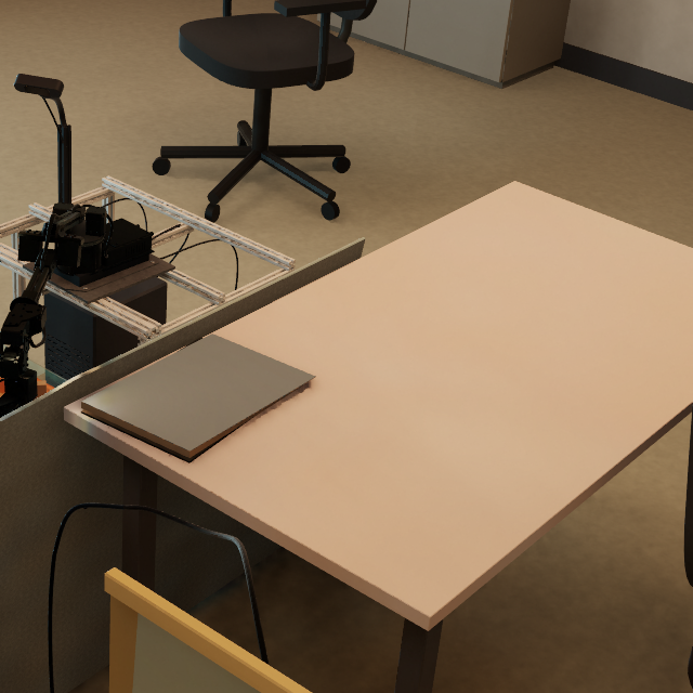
[INFO] camera range to the grey rectangular slab at 209,373: 7.9 ft.
[INFO] 3D distance between the grey rectangular slab at 209,373 and pixel 559,631: 3.4 ft.
[INFO] depth of pixel 113,201: 10.7 ft.
